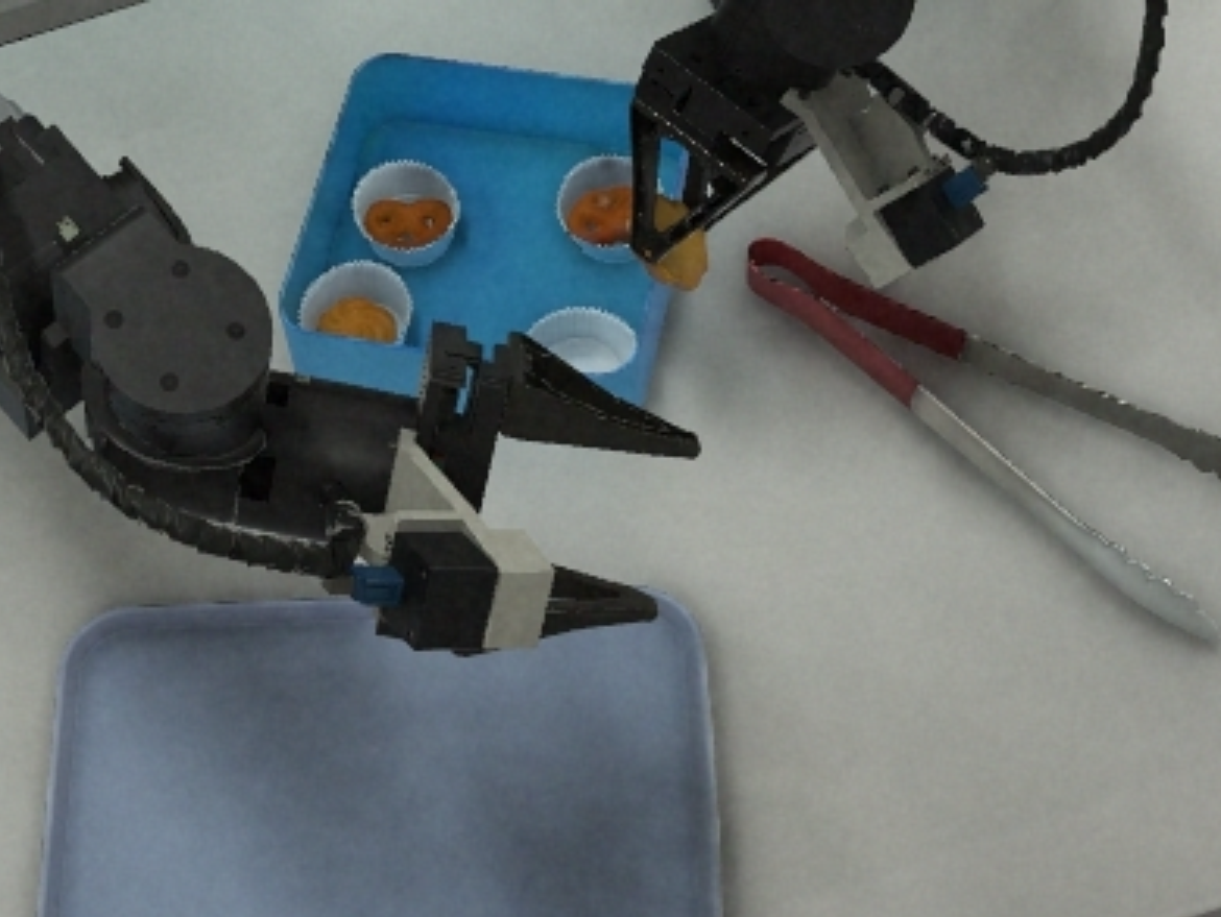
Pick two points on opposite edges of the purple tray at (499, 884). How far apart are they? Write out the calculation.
True size: about 31.4 cm
Edge pixels: (44, 828), (716, 809)
Size in pixels = sqrt((716 - 44)^2 + (828 - 809)^2) = 672 px
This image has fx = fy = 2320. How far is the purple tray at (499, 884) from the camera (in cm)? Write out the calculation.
Depth = focal length * true size / size in pixels = 2320 * 31.4 / 672 = 108.4 cm
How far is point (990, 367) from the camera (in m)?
1.17
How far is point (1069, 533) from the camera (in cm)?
110.3
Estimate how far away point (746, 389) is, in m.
1.18
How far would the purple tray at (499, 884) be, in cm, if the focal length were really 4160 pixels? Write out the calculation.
Depth = focal length * true size / size in pixels = 4160 * 31.4 / 672 = 194.4 cm
